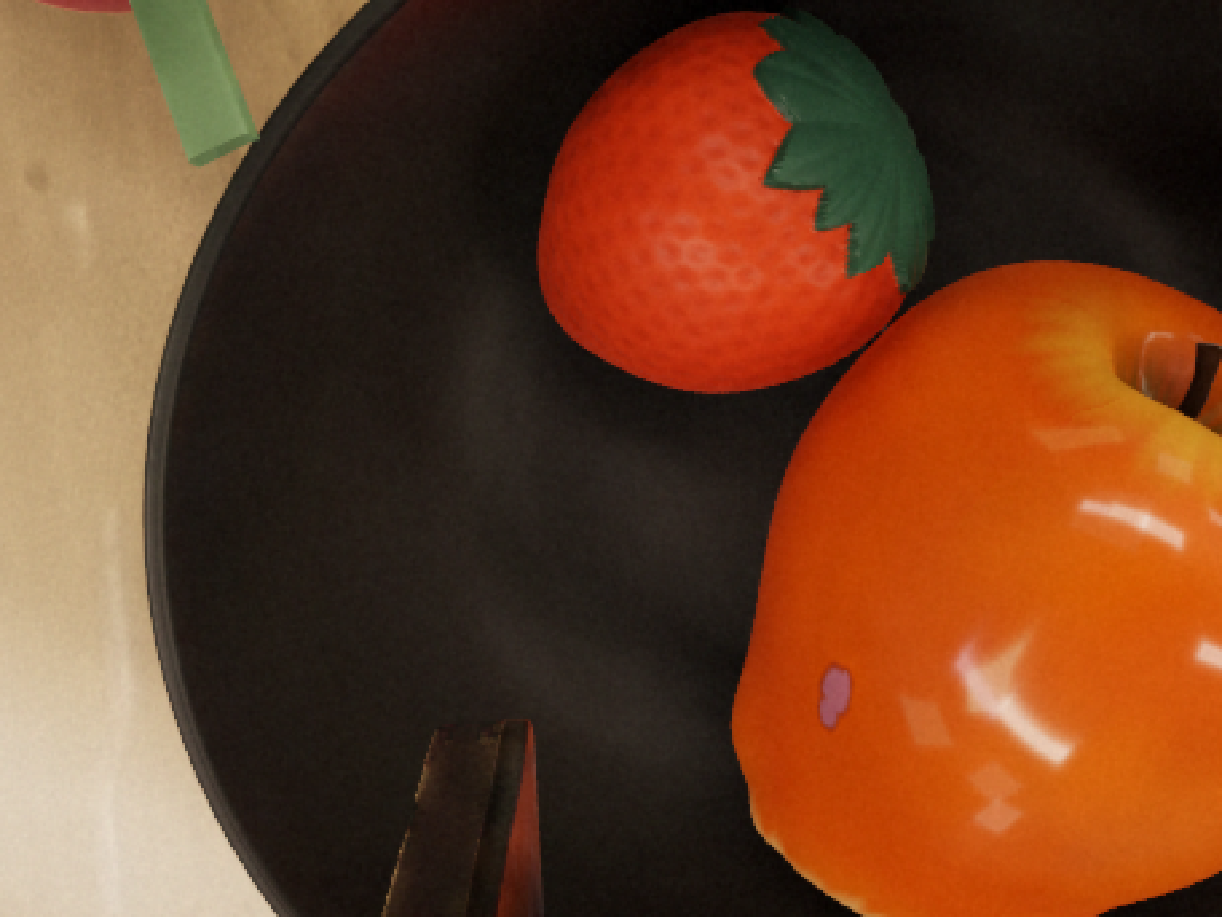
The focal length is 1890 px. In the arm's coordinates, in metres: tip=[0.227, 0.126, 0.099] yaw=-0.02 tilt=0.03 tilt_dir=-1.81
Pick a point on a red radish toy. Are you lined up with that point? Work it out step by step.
Red radish toy: at (191, 30)
Where the gripper would land: (939, 542)
Error right in the image ≈ -0.070 m
Error up in the image ≈ 0.060 m
Image right, in the arm's axes = (cos(yaw), sin(yaw)) = (cos(-0.02), sin(-0.02)) = (1.000, -0.020)
Image up, in the arm's axes = (-sin(yaw), cos(yaw)) = (0.020, 1.000)
Move = error right × image right + error up × image up = -0.070 × (1.000, -0.020) + 0.060 × (0.020, 1.000) = (-0.069, 0.061) m
Target = tip + move = (0.227, 0.126) + (-0.069, 0.061) = (0.158, 0.187) m
Distance to move = √((-0.069)² + 0.061²) = 0.092 m
Lined up (within 0.02 m)? 0.092 ≥ 0.02, so no
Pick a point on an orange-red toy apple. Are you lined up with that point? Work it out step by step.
Orange-red toy apple: at (1067, 677)
Where the gripper would land: (939, 542)
Error right in the image ≈ 0.013 m
Error up in the image ≈ -0.012 m
Image right, in the arm's axes = (cos(yaw), sin(yaw)) = (cos(-0.02), sin(-0.02)) = (1.000, -0.020)
Image up, in the arm's axes = (-sin(yaw), cos(yaw)) = (0.020, 1.000)
Move = error right × image right + error up × image up = 0.013 × (1.000, -0.020) + (-0.012) × (0.020, 1.000) = (0.013, -0.012) m
Target = tip + move = (0.227, 0.126) + (0.013, -0.012) = (0.240, 0.114) m
Distance to move = √(0.013² + (-0.012)²) = 0.018 m
Lined up (within 0.02 m)? 0.018 < 0.02, so yes
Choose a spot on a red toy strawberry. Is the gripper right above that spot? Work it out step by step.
Red toy strawberry: at (751, 140)
Where the gripper would land: (939, 542)
Error right in the image ≈ -0.019 m
Error up in the image ≈ 0.042 m
Image right, in the arm's axes = (cos(yaw), sin(yaw)) = (cos(-0.02), sin(-0.02)) = (1.000, -0.020)
Image up, in the arm's axes = (-sin(yaw), cos(yaw)) = (0.020, 1.000)
Move = error right × image right + error up × image up = -0.019 × (1.000, -0.020) + 0.042 × (0.020, 1.000) = (-0.018, 0.042) m
Target = tip + move = (0.227, 0.126) + (-0.018, 0.042) = (0.209, 0.168) m
Distance to move = √((-0.018)² + 0.042²) = 0.046 m
Lined up (within 0.02 m)? 0.046 ≥ 0.02, so no
